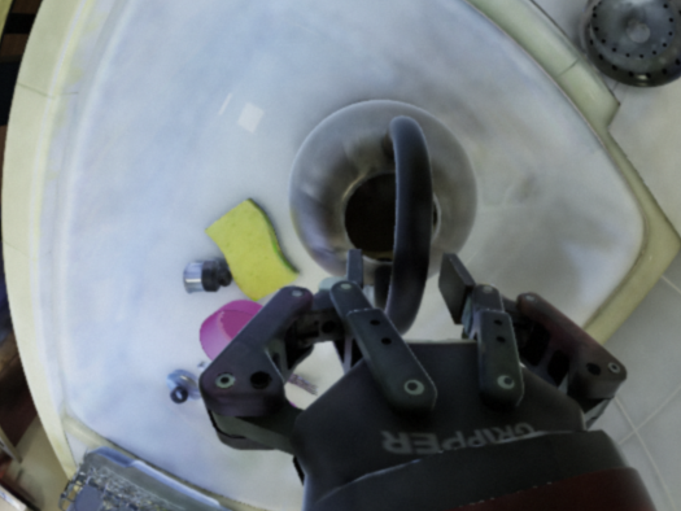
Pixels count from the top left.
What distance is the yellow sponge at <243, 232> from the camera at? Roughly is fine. 14 inches or so.
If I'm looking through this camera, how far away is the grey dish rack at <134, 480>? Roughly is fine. It's 15 inches away.
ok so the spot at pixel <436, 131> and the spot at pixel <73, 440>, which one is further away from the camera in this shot My answer is the spot at pixel <73, 440>.
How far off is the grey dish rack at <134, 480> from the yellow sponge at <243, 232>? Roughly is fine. roughly 19 inches
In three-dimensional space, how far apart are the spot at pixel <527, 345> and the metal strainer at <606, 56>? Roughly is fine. Looks like 8 inches.
